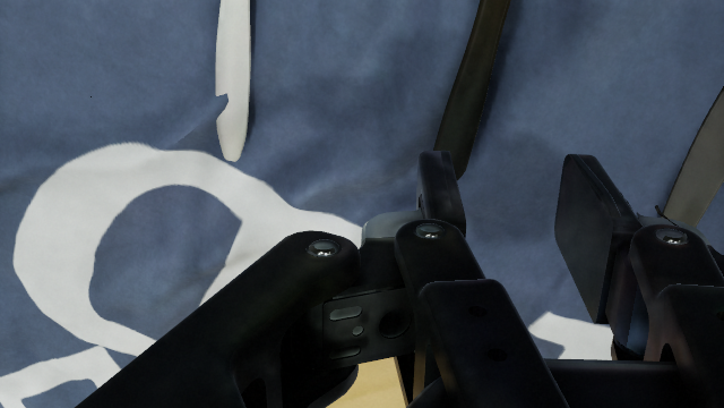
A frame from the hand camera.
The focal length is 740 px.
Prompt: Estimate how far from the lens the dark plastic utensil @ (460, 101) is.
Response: 21.3 cm

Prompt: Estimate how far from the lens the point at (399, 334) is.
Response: 12.7 cm

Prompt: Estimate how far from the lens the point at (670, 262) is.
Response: 11.8 cm

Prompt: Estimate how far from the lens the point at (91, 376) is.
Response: 30.7 cm

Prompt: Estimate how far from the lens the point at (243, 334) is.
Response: 9.9 cm

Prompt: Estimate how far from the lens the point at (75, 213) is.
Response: 26.2 cm

